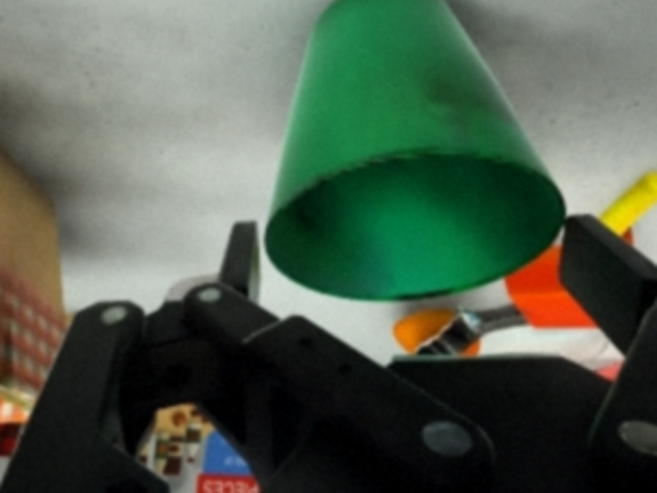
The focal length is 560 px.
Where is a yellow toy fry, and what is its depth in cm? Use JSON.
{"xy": [636, 202], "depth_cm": 27.3}
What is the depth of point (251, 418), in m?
0.10
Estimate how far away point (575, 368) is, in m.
0.10
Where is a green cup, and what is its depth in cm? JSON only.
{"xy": [377, 178], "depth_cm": 20.3}
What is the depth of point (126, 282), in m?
0.35
